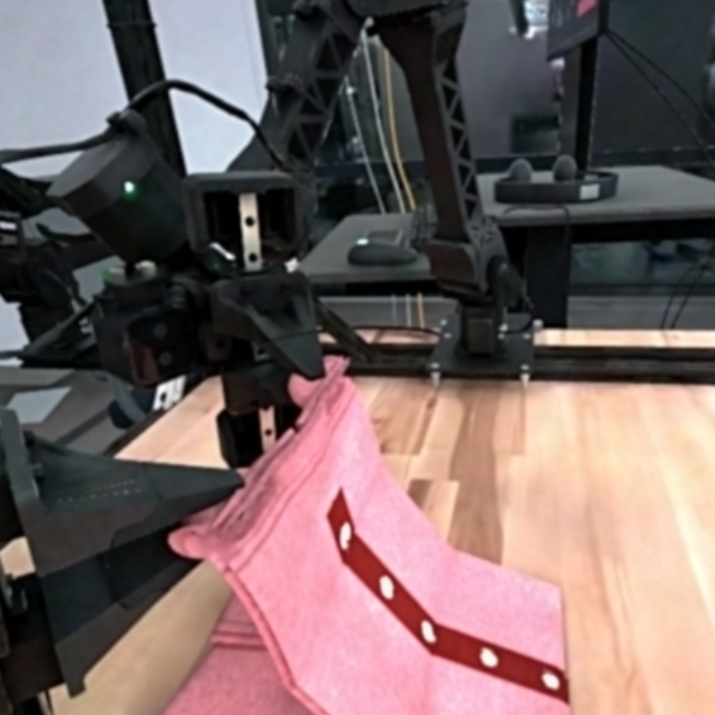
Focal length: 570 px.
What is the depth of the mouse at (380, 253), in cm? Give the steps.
True size ≈ 11.6 cm
Edges: (347, 253), (416, 253)
Size in pixels = 416 - 347 = 69 px
Distance from the camera = focal length · true size / size in pixels = 570 · 11.6 / 69 = 95.8 cm
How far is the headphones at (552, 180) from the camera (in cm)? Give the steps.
True size ≈ 20.5 cm
Edges: (496, 180), (618, 180)
Size in pixels = 618 - 496 = 122 px
Distance from the camera = focal length · true size / size in pixels = 570 · 20.5 / 122 = 95.8 cm
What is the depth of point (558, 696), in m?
0.305
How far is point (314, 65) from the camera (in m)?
0.422
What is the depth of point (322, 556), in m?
0.261
